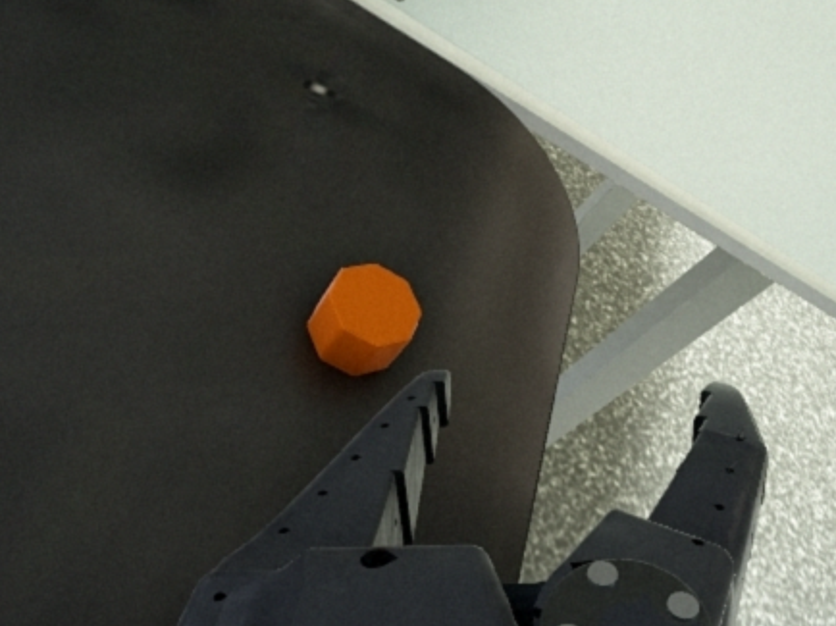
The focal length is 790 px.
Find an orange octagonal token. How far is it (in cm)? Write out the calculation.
Location: (347, 322)
Edges: (334, 365), (395, 275)
Apparent span = √((395 − 334)² + (365 − 275)²) = 109 px
True span ≈ 3.4 cm
Depth = focal length × true span ÷ apparent span = 790 × 3.4 ÷ 109 = 24.6 cm
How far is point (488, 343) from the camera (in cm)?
29.0
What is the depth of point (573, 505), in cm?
116.6
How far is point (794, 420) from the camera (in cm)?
155.5
